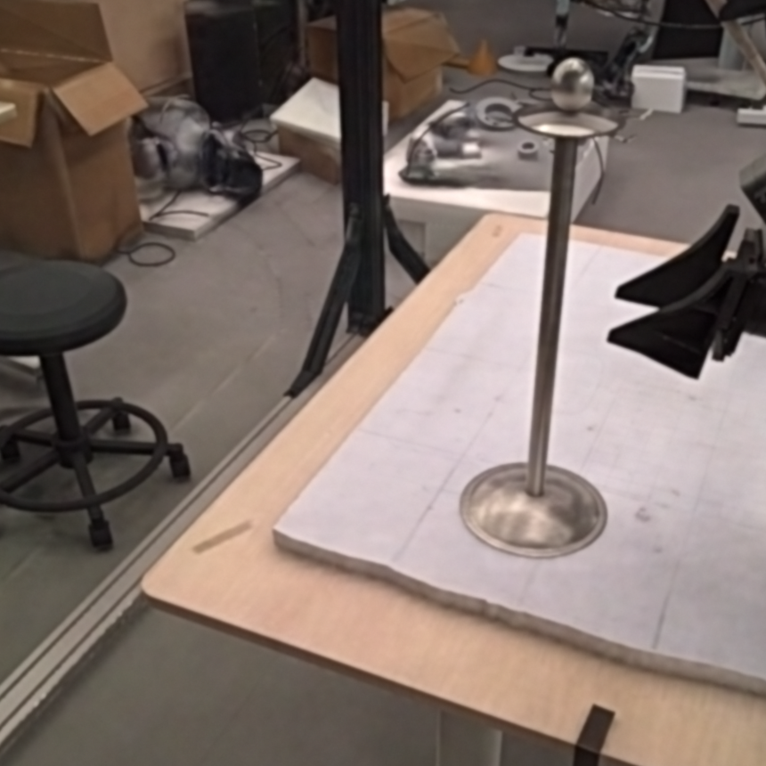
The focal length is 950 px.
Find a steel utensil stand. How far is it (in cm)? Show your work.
Pixel: (529, 513)
Endpoints: (518, 555), (574, 57)
Size in the image = sqrt((574 - 518)**2 + (555 - 57)**2) = 501 px
Physical size ~ 44.7 cm
Depth = focal length * physical size / size in the image = 950 * 44.7 / 501 = 84.8 cm
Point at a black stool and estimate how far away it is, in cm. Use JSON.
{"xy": [81, 300], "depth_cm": 172.5}
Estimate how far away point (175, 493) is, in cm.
199.3
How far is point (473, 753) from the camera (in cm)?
102.8
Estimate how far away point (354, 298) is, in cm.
247.6
